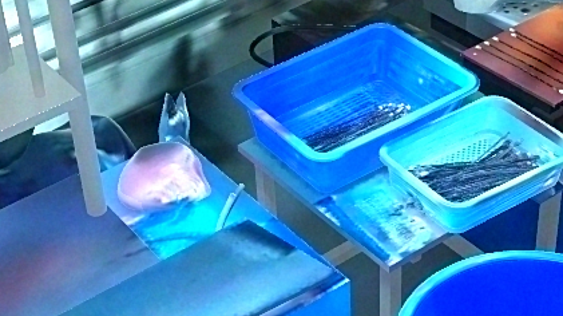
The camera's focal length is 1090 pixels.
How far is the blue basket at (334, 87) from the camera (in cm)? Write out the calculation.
True size ≈ 44.8 cm
Opposite edges: (264, 146), (445, 56)
Apparent size = √((445 - 264)² + (146 - 56)²) = 202 px
Depth = focal length × true size / apparent size = 1090 × 44.8 / 202 = 241.7 cm
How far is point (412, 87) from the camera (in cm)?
250.0
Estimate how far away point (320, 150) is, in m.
2.346
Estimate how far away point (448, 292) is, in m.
2.094
